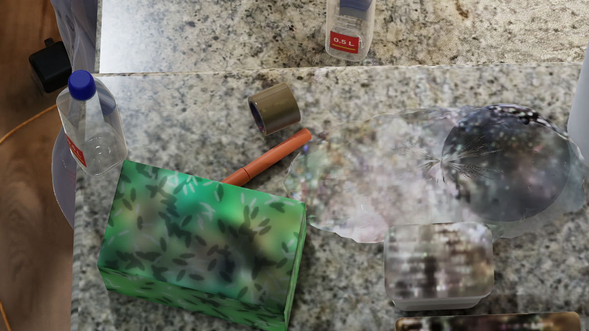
The bottle at (341, 34) is at a depth of 203 centimeters.
The real width of the container at (411, 253) is roughly 13 centimeters.
The distance from the green box at (146, 251) to the plastic wrap at (471, 175) is 41 centimeters.
